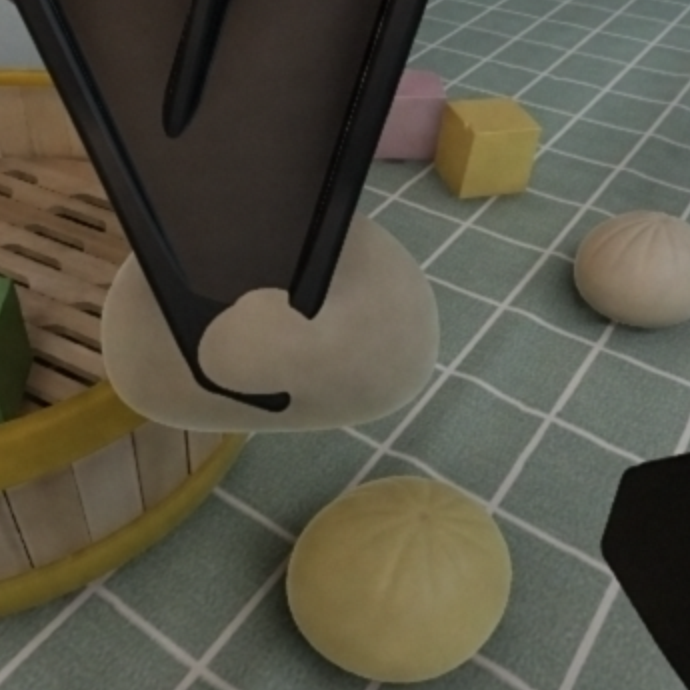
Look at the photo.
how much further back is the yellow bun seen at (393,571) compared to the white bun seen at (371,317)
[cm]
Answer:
around 7.6 cm
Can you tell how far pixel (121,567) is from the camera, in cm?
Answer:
around 20.1 cm
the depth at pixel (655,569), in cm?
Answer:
around 7.5 cm
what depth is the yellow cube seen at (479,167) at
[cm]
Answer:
around 35.8 cm
